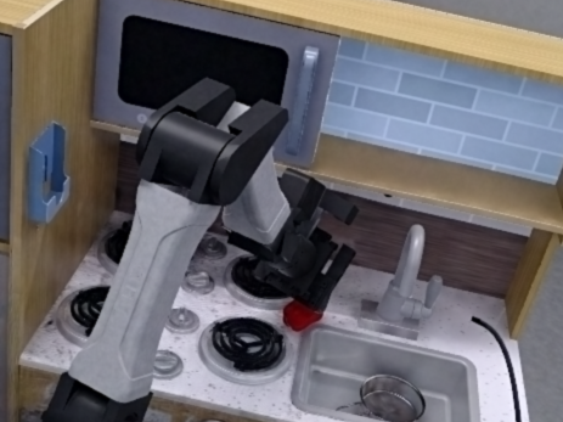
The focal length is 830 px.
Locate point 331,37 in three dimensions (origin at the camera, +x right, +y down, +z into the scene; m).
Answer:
(0.063, -0.219, 1.046)

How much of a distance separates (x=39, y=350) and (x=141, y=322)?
41.5cm

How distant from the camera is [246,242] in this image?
99.5cm

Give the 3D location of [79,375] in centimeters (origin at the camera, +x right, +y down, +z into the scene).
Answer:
(-18.3, 14.9, 76.2)

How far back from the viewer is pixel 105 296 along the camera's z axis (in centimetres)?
119.2

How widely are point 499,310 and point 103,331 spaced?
79.7 cm

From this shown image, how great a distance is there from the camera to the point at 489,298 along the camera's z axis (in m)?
1.383

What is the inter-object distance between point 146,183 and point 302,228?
1.309 feet

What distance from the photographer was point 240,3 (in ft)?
3.422

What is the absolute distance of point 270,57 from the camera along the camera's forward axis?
1.079 meters

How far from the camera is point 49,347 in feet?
3.653

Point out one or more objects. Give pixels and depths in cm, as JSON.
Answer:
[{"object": "tap spout", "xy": [406, 276], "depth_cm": 113.3}]

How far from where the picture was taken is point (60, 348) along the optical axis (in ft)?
3.658

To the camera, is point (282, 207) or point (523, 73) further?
point (523, 73)

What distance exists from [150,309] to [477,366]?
647mm

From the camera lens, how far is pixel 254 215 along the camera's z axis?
901 mm

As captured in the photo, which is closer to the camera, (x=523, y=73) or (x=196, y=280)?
(x=523, y=73)

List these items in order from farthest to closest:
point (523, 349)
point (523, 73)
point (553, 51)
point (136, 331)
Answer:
point (523, 349), point (553, 51), point (523, 73), point (136, 331)
